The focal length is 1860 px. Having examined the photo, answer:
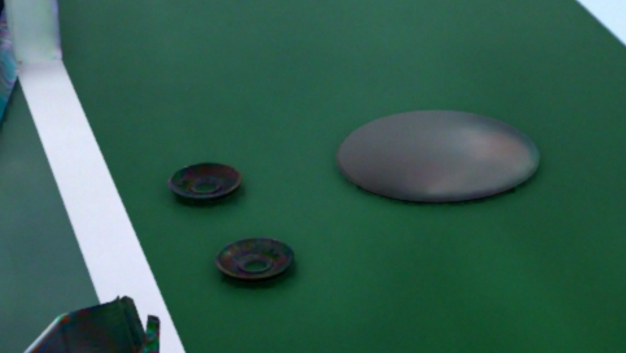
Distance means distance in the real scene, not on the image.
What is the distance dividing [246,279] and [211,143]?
16.6cm

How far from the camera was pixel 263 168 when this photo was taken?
105.1 cm

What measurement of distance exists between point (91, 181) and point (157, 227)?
0.216ft

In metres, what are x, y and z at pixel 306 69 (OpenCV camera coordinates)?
(-0.004, -0.067, 1.164)

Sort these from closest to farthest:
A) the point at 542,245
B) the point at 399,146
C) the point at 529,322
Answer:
1. the point at 529,322
2. the point at 542,245
3. the point at 399,146

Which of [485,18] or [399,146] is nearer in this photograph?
[399,146]

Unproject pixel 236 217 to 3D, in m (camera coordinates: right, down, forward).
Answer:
(-0.041, 0.022, 1.003)

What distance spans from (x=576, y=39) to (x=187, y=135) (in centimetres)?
26.6

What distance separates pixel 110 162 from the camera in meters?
1.06

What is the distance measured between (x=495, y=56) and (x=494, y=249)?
23.8 cm

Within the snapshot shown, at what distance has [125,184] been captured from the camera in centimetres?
104.1

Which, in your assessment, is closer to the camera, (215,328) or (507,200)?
(215,328)

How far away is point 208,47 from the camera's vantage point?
1.20m

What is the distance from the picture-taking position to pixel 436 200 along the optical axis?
3.289 ft

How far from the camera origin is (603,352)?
34.39 inches

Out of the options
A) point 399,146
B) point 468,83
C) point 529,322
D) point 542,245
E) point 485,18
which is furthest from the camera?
point 485,18

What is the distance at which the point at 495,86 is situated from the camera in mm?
1131

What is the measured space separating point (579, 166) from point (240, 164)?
191 millimetres

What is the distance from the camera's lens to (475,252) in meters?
0.96

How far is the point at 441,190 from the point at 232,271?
0.13 m

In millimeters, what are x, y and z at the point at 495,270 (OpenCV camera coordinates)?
(92, 48, 942)

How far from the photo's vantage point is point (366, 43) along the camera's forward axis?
3.919 ft

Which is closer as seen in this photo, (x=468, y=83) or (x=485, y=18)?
(x=468, y=83)
